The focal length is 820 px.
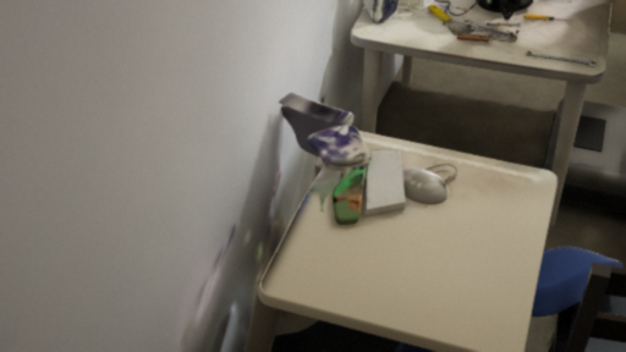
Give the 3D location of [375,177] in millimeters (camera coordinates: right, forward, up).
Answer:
(167, 2172, -5)

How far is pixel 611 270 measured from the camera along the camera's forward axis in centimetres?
171.7

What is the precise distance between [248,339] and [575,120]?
1.323 m

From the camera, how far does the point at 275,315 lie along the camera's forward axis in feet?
6.563

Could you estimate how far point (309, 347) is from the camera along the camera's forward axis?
248.5 cm

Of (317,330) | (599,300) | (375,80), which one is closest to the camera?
(599,300)

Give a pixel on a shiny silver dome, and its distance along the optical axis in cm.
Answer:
(417, 180), 215.0 cm

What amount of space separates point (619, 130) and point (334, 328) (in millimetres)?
1399

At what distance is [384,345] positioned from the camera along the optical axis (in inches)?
97.50

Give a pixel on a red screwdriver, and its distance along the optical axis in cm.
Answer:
[472, 36], 265.0 cm

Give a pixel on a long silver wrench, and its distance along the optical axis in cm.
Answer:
(537, 54), 258.7 cm

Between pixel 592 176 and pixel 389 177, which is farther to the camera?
pixel 592 176

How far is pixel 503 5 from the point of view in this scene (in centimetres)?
265.3

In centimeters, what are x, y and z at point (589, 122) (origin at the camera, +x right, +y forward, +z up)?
(106.3, 313.6, 20.4)

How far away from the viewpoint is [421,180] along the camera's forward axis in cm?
214.7

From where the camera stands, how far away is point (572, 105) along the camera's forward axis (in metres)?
2.643

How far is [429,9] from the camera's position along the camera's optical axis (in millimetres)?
2796

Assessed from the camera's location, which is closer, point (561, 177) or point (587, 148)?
point (561, 177)

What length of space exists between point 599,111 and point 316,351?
5.062 feet

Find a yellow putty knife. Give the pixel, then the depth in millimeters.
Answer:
[454, 27], 2728 millimeters

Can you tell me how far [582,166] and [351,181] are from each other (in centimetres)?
117.4

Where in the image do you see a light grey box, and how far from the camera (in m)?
[383, 191], 2.132 m
